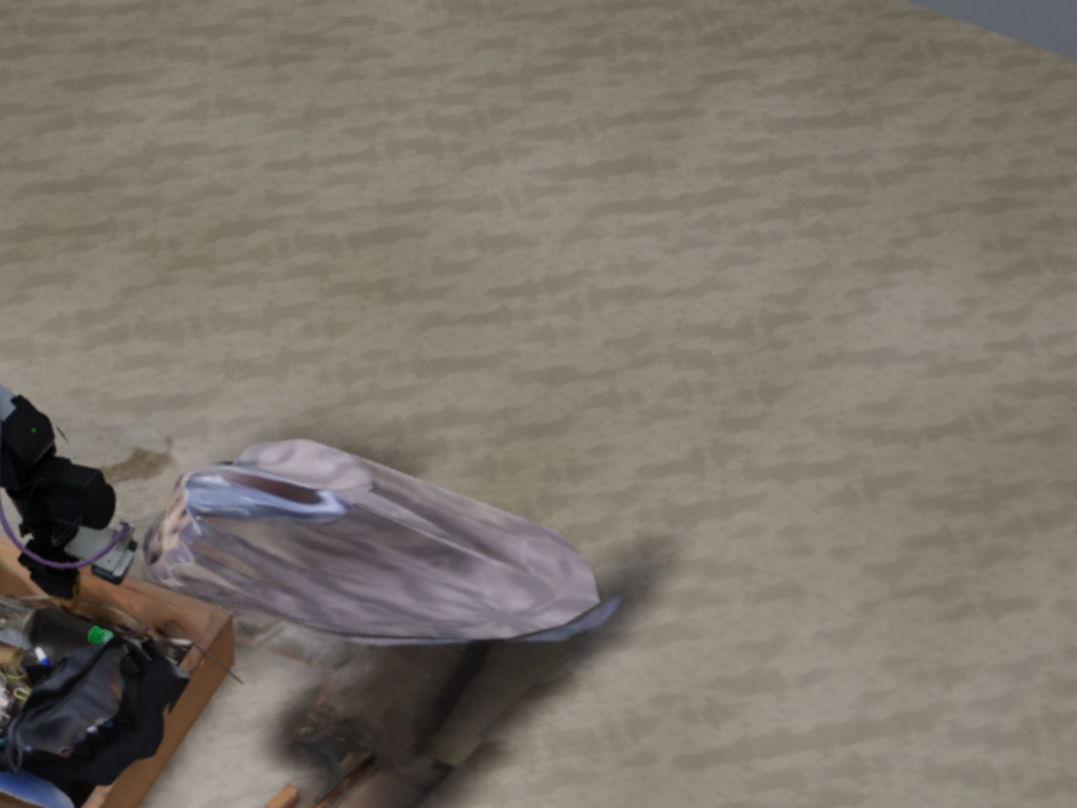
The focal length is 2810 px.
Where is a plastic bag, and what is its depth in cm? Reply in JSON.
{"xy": [345, 573], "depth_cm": 357.1}
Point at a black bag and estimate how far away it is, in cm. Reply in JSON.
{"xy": [79, 751], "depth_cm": 329.8}
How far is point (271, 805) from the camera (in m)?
3.409
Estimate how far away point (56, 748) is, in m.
3.290
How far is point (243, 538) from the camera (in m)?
3.519
